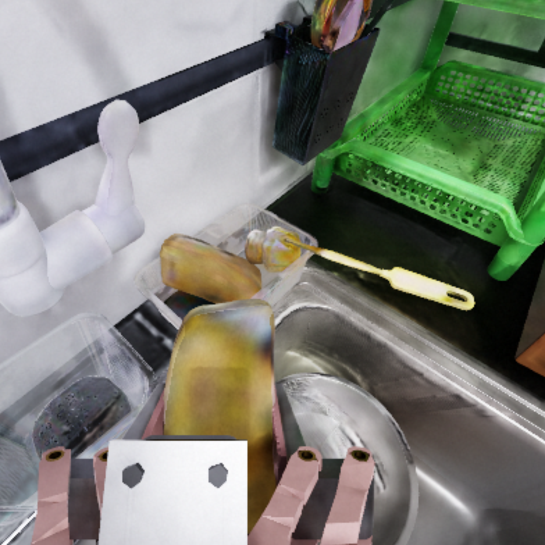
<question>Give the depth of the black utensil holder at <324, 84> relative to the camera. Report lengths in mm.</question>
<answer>About 320 mm from the camera.</answer>
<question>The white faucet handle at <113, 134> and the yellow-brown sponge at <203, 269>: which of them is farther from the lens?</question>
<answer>I'd go with the yellow-brown sponge.</answer>
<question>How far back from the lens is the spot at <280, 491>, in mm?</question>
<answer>About 119 mm.</answer>
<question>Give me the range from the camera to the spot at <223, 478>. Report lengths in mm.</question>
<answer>Roughly 72 mm.</answer>
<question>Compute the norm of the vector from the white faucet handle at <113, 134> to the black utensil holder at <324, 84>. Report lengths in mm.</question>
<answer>Roughly 216 mm in a straight line.</answer>
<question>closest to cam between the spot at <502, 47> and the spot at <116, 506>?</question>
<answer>The spot at <116, 506> is closest.</answer>
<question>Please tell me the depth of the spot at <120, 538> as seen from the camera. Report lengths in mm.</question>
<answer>Roughly 70 mm.</answer>
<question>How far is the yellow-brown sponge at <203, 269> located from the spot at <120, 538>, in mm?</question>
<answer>Best guess: 285 mm.</answer>
